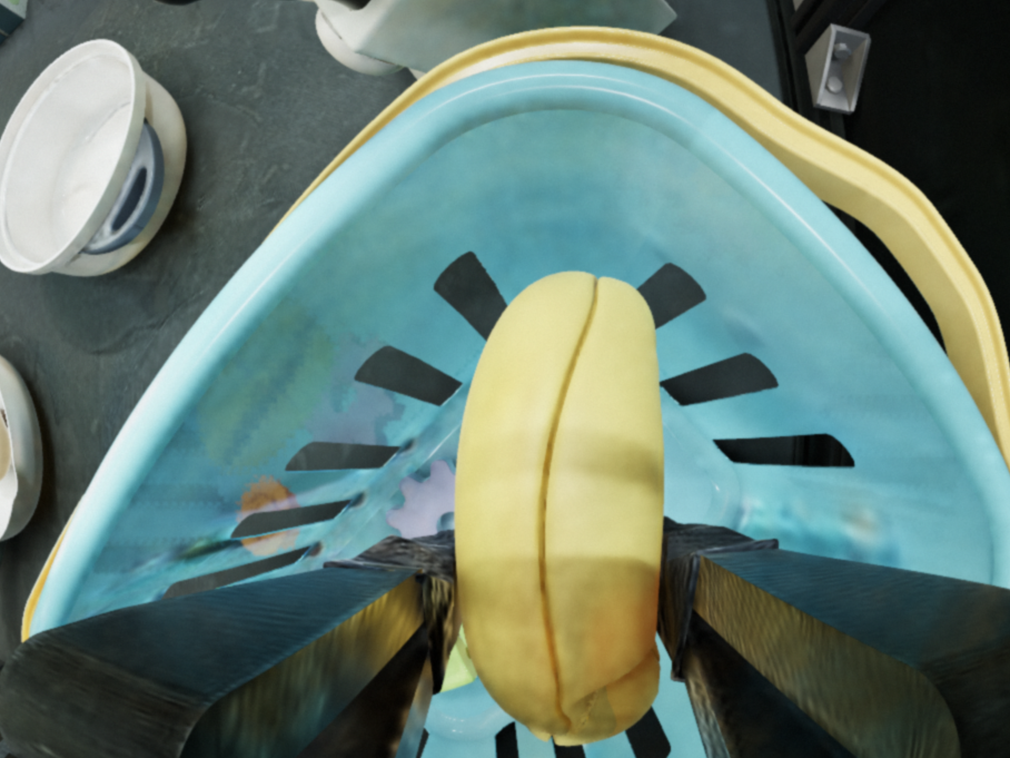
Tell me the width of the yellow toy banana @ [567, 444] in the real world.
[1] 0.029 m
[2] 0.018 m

1

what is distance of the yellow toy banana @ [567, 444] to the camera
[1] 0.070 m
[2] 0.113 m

1

